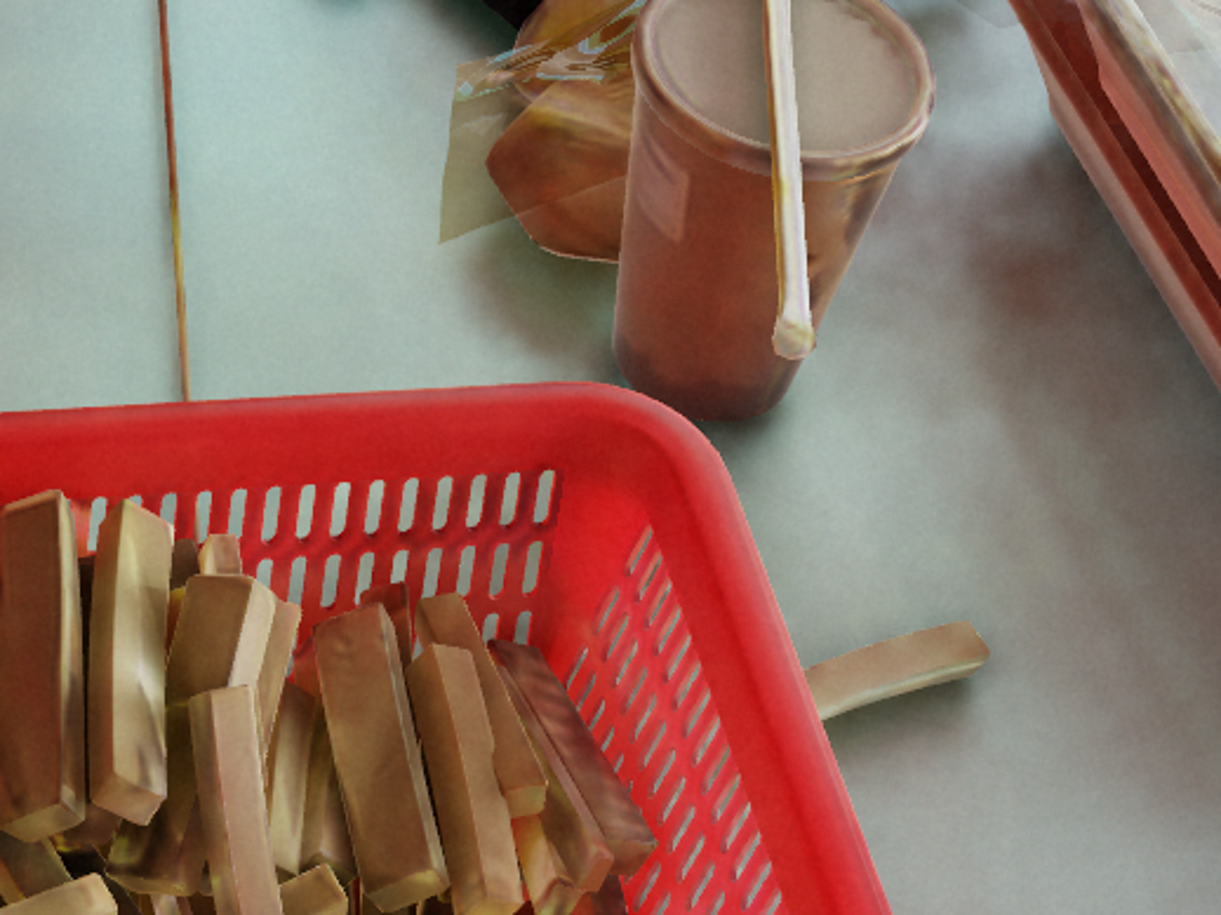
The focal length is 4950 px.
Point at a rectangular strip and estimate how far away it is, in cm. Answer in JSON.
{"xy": [363, 716], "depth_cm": 135.6}
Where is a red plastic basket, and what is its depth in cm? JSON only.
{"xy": [624, 490], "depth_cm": 140.5}
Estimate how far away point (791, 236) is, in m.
1.421
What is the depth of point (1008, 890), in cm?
143.5
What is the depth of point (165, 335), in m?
1.544
